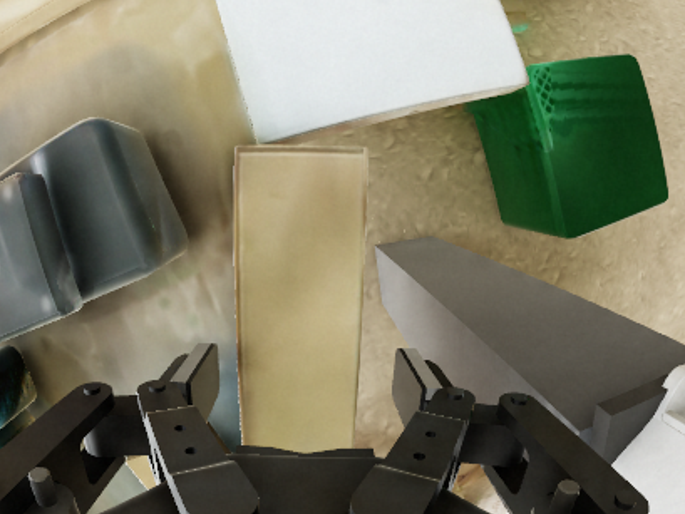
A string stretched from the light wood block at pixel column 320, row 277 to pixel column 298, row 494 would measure nine centimetres.
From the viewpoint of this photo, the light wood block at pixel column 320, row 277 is fifteen centimetres away.
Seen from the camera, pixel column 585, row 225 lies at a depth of sixty-nine centimetres.
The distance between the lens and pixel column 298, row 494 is seven centimetres.
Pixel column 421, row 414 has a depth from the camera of nine centimetres.
